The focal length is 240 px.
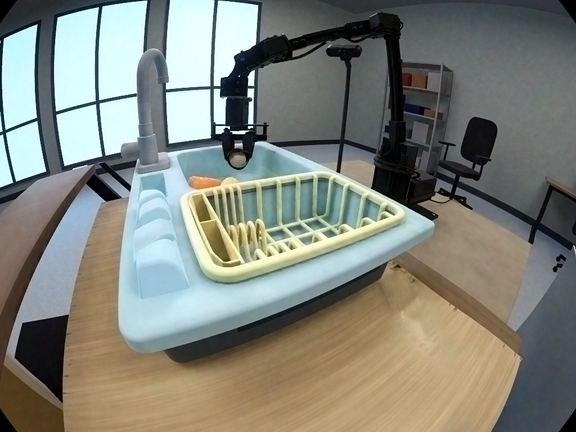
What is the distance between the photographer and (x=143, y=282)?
0.11 metres

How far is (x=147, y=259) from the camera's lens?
11.0 cm

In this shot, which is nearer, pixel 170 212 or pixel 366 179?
pixel 170 212

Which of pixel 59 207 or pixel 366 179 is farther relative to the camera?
pixel 366 179

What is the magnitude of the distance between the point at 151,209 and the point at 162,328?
9.6 cm

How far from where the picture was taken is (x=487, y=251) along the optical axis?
41.4 centimetres

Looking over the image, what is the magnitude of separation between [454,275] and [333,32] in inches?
19.07

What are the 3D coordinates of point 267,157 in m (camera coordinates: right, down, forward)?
(-0.038, -0.109, 0.433)

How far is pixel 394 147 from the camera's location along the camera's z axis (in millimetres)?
451

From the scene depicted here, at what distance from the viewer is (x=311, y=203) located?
0.31m

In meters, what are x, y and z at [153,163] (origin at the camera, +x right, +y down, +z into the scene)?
(-0.194, -0.076, 0.302)

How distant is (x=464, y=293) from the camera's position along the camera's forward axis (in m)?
0.24

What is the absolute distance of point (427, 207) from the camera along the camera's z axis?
60.4cm

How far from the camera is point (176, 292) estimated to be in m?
0.12

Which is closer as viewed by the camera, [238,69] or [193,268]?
[193,268]

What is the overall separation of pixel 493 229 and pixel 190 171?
788 mm

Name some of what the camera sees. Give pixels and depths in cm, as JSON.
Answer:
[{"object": "grey toy faucet", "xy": [145, 141], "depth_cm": 28.2}, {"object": "yellow dish rack", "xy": [211, 226], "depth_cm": 17.6}]

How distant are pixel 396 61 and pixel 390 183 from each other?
0.832 feet
